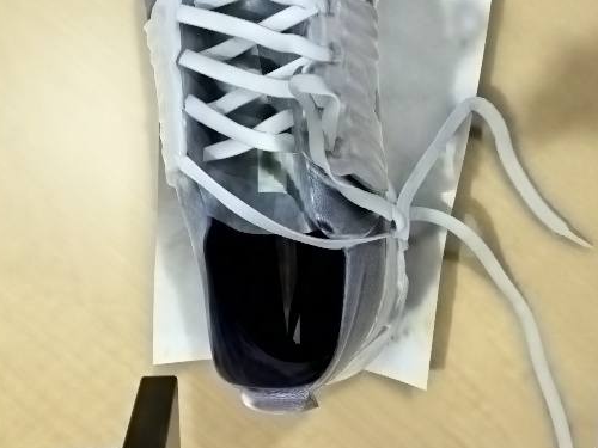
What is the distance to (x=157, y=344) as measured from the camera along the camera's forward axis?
35.9 cm

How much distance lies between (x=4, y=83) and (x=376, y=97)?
18.9 cm

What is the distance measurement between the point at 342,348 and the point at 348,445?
0.14m

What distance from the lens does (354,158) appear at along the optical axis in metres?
0.26

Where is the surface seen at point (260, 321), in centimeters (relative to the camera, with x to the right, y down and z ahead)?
(-1.7, 4.3, 33.7)

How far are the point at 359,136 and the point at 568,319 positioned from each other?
156 mm

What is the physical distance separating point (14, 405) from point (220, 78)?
252 millimetres

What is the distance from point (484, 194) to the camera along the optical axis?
0.34m

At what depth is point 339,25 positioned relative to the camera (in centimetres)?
25.5

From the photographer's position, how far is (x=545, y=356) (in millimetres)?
362

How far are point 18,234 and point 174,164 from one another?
0.16 metres

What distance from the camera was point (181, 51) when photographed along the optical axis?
0.26 m

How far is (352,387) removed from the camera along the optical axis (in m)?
0.38

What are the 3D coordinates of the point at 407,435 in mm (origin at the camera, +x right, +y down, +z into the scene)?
(53, 105, 382)

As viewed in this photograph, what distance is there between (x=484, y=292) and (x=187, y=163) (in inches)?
6.63

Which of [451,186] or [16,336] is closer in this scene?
[451,186]

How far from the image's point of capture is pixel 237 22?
0.25 meters

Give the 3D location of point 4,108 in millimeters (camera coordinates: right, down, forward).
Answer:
(-142, -56, 362)

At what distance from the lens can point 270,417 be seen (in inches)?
15.34
